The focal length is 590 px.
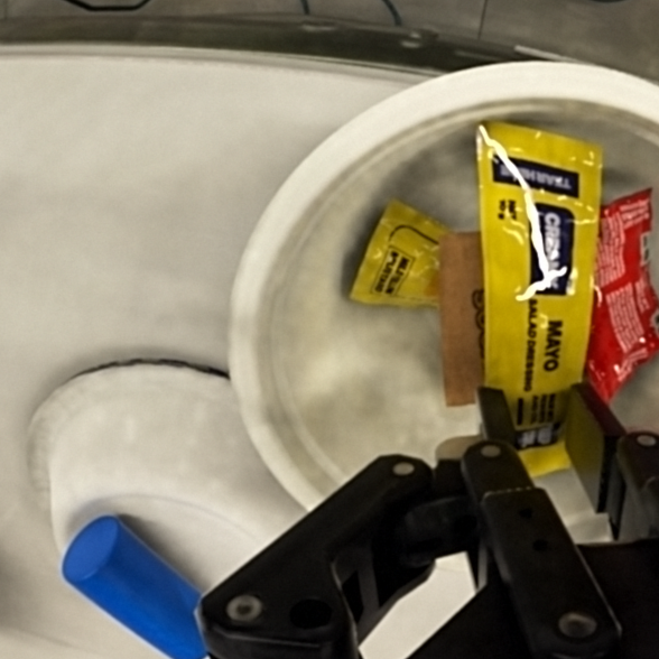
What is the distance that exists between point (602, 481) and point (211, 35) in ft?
0.68

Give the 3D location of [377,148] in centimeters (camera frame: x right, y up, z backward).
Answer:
(0.9, 3.7, -11.9)

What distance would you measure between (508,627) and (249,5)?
3.412 ft

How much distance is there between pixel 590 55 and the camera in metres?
0.87

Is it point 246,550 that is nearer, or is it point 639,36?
point 246,550

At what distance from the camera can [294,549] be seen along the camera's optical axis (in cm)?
9.4

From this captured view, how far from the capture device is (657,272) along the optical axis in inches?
6.68

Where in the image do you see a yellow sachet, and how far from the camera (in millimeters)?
(560, 241), 132 millimeters

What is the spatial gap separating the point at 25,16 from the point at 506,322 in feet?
3.94

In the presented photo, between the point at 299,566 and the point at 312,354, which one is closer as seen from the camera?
the point at 299,566

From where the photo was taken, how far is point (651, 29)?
2.713ft

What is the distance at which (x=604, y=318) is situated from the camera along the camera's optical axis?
158 millimetres

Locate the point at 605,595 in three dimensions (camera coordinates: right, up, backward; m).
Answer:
(0.040, -0.041, -0.077)

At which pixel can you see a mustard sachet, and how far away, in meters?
(411, 280), 0.173 meters

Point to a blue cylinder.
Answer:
(164,622)

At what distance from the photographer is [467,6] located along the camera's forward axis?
0.87 meters

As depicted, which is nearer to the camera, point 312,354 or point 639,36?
point 312,354

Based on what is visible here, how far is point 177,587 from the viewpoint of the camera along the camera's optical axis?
0.654 feet

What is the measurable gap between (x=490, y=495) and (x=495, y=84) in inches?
3.08

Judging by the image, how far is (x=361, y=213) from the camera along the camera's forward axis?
168 mm
